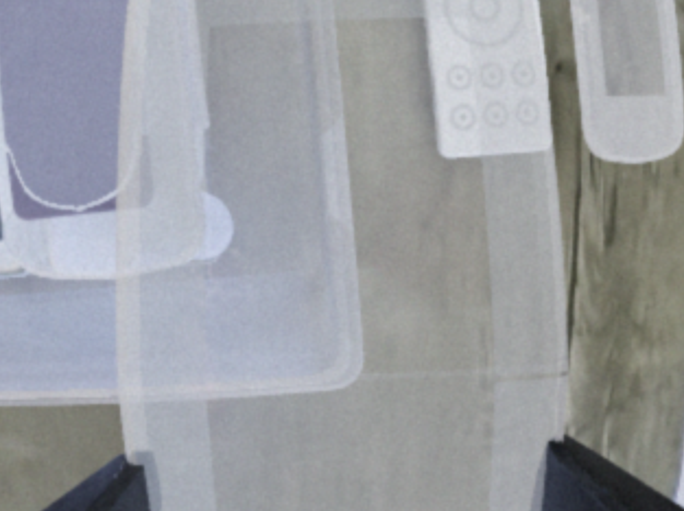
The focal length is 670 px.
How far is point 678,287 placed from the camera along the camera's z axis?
0.259 metres

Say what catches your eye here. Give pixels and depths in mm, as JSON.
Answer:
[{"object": "large clear silicone cover", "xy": [298, 498], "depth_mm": 96}]

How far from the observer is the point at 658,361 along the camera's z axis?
0.264 metres

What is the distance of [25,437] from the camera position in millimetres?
255

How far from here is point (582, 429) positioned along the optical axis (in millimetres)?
267

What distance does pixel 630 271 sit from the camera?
25.6cm

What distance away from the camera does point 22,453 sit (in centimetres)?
25.7

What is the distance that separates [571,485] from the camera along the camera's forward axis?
0.255 ft
